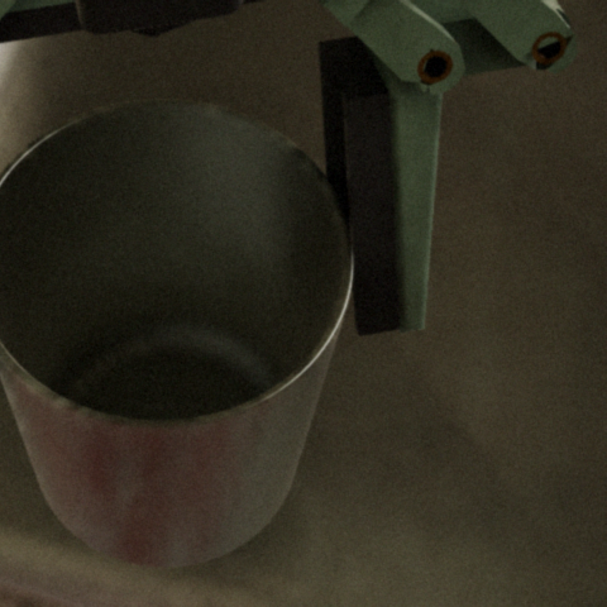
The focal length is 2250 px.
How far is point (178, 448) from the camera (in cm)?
38.7
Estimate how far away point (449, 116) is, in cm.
54.8
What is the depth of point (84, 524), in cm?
43.6
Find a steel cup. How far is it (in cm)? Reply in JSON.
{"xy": [204, 229], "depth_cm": 44.1}
